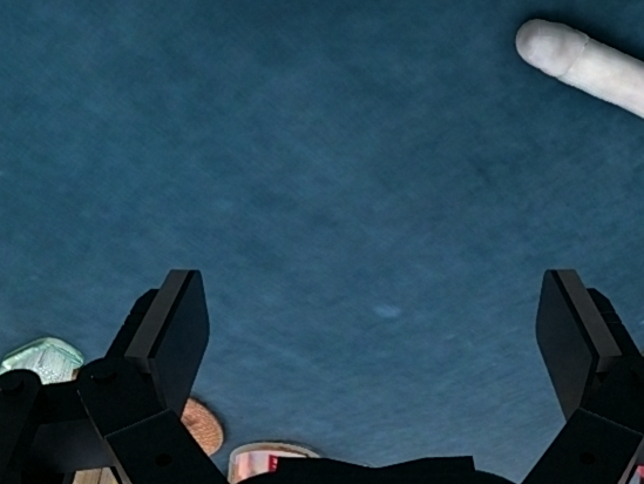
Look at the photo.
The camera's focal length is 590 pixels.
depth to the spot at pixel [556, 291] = 12.9 cm.
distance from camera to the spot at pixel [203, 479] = 7.8 cm.
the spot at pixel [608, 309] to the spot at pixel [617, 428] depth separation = 4.4 cm.
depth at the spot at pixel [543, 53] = 20.8 cm.
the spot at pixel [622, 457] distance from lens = 7.6 cm.
